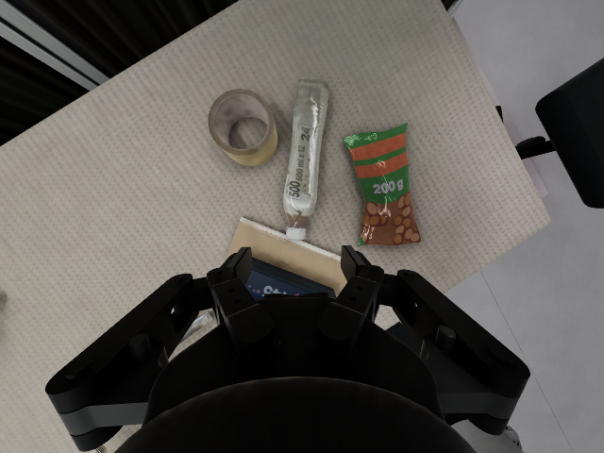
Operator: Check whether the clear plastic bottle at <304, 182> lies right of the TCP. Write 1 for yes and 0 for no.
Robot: 1
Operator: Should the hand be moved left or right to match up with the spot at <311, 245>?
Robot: Right.
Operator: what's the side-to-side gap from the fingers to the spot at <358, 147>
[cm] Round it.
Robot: 10 cm right.
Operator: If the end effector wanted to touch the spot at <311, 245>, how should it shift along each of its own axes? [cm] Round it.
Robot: 2 cm right, 5 cm down, 14 cm forward.
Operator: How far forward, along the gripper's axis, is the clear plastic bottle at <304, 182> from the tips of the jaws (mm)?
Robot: ~122 mm.
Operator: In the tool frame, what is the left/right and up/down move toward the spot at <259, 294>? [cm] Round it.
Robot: 6 cm left, 10 cm down.
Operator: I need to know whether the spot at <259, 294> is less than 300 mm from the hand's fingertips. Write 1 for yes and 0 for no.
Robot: 1
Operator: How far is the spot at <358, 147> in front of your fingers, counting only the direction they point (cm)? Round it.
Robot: ~17 cm.
